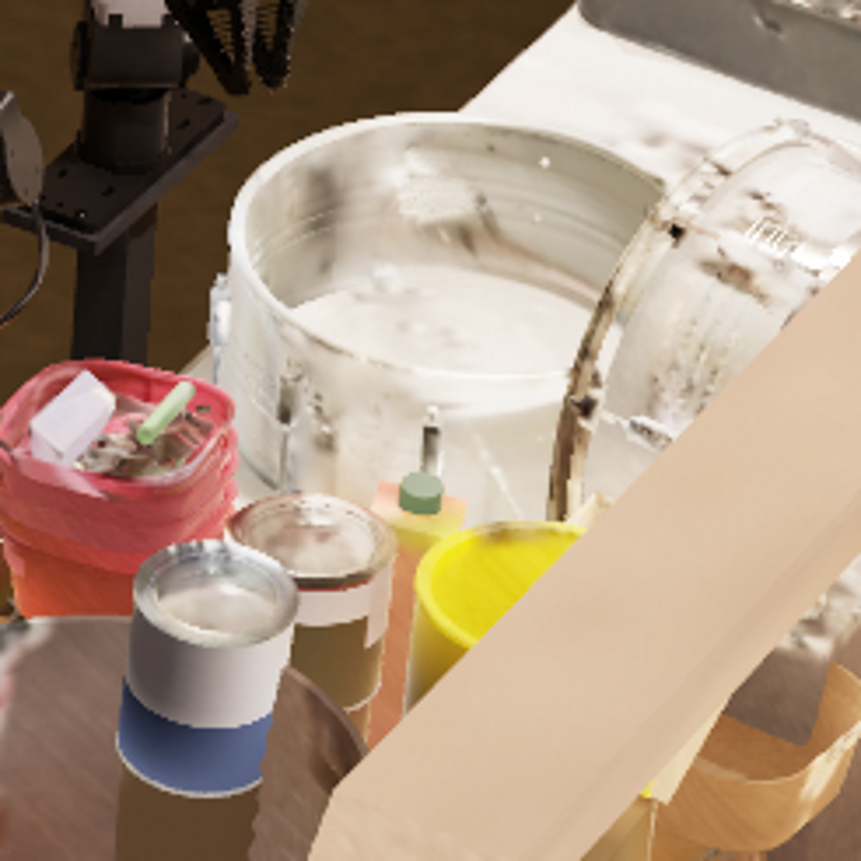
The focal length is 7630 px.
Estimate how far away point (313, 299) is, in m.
5.459
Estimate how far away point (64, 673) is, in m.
4.602
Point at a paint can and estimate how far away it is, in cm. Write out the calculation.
Location: (187, 729)
Edges: (122, 704), (272, 723)
Apparent size = √((272 − 122)² + (723 − 704)²) = 151 px
Physical size ≈ 9.1 cm
Distance from the camera = focal length × physical size ÷ apparent size = 7630 × 9.1 ÷ 151 = 459.8 cm
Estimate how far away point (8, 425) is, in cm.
469.2
